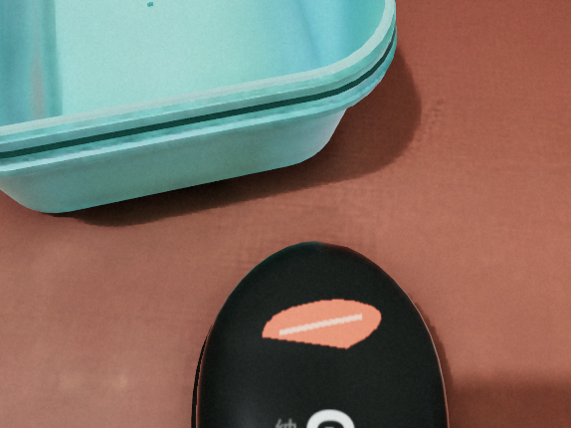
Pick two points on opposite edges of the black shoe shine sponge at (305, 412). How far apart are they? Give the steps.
Real size ~ 5.1 cm
Opposite edges: (192, 412), (448, 412)
Size in pixels = 448 - 192 = 256 px
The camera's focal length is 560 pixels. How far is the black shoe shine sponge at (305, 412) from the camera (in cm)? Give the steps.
Depth = focal length * real size / size in pixels = 560 * 5.1 / 256 = 11.2 cm
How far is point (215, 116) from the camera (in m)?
0.120
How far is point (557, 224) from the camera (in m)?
0.163
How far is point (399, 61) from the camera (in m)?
0.189
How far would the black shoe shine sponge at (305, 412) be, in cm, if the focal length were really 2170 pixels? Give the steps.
Depth = focal length * real size / size in pixels = 2170 * 5.1 / 256 = 43.2 cm
